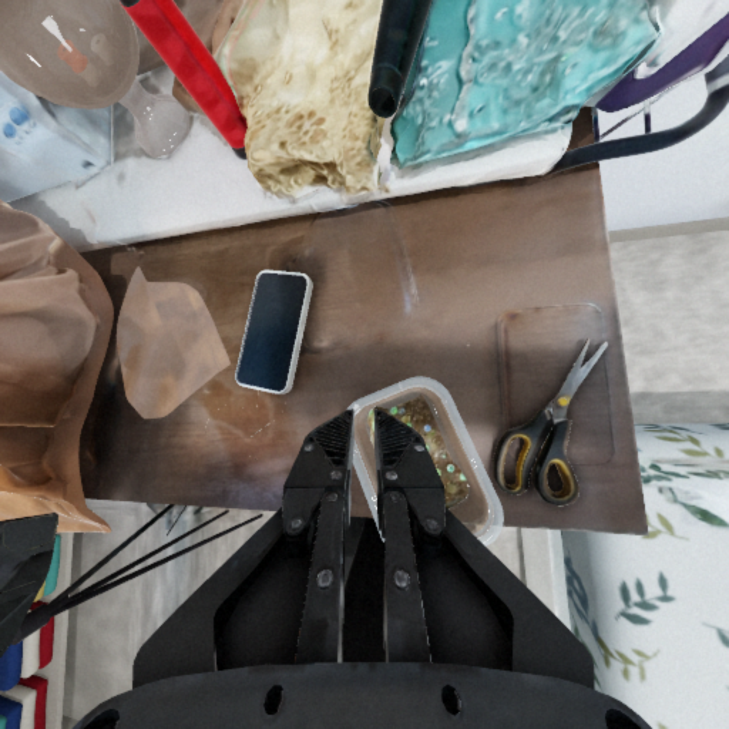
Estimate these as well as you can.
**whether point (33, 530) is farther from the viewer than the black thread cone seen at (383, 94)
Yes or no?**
no

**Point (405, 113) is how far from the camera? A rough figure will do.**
roughly 21 cm

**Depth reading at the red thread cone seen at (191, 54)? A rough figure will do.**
roughly 19 cm

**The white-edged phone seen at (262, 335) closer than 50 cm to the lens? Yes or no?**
yes

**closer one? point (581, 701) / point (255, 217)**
point (581, 701)

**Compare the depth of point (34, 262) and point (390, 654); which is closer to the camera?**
point (390, 654)

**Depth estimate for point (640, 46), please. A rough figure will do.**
roughly 16 cm

